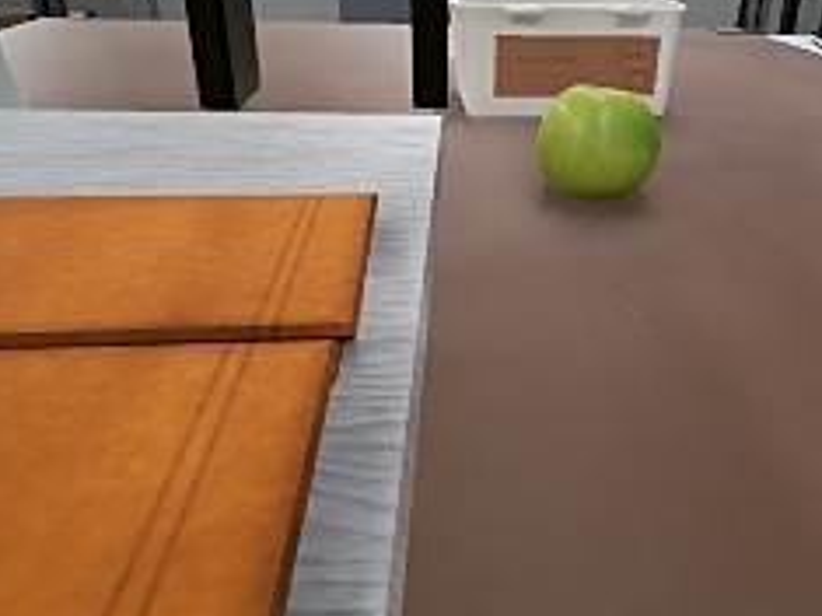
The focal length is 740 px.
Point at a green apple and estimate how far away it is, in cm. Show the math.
Position in the image: (606, 141)
Endpoints: (538, 133), (657, 156)
Span in the image = sqrt((657 - 538)^2 + (156 - 133)^2) = 121 px
Real span: about 8.1 cm
Depth = focal length * real span / span in the image = 740 * 8.1 / 121 = 49.5 cm
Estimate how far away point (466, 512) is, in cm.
24.4
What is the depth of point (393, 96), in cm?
79.0
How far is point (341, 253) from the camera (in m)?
0.170
